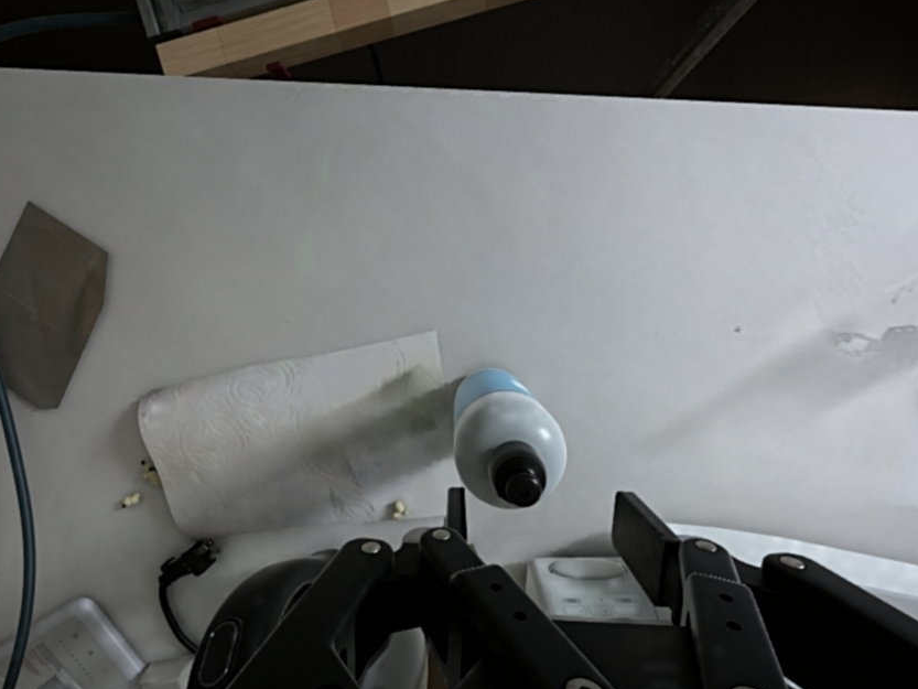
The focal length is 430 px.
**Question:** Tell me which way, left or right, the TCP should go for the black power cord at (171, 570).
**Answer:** Left.

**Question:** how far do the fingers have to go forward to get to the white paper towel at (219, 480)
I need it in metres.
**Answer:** About 0.223 m.

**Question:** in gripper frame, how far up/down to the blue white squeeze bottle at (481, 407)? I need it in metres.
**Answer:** 0.022 m up.

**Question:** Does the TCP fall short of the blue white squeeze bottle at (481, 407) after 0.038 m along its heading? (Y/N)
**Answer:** Y.

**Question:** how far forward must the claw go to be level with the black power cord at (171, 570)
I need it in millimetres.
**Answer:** About 216 mm.

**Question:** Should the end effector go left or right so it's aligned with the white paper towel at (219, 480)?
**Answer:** Left.

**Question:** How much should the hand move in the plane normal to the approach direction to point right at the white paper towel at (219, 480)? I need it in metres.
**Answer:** 0.253 m left, then 0.082 m down.

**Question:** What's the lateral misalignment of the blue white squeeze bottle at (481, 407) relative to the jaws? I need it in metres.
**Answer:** 0.017 m left.

